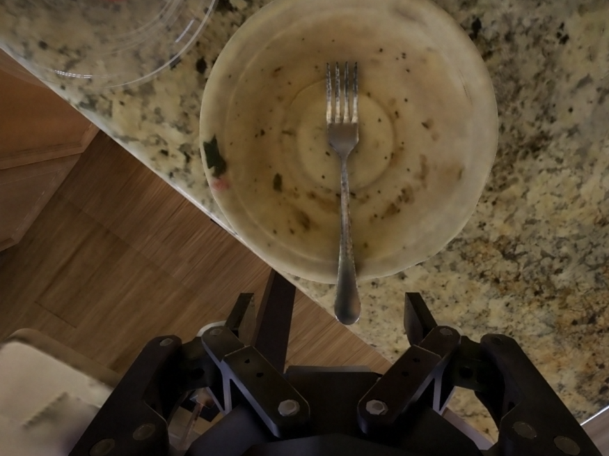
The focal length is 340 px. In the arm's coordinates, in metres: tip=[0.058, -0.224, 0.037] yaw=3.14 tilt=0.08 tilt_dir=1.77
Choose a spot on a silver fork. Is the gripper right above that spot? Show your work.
Silver fork: at (348, 290)
Going straight down, the gripper lands at: (327, 235)
Offset right in the picture ≈ 0.015 m
Offset up in the picture ≈ -0.030 m
Picture right, in the arm's axes = (cos(yaw), sin(yaw)) = (cos(3.14), sin(3.14)) = (-1.000, 0.002)
Picture up, in the arm's axes = (-sin(yaw), cos(yaw)) = (-0.002, -1.000)
Move = offset right × picture right + offset up × picture up = 0.015 × (-1.000, 0.002) + (-0.030) × (-0.002, -1.000) = (-0.015, 0.030) m
New position = tip + move = (0.058, -0.224) + (-0.015, 0.030) = (0.043, -0.194) m
Distance to move = √((-0.015)² + 0.030²) = 0.034 m
Lined up (within 0.02 m)? 0.034 ≥ 0.02, so no
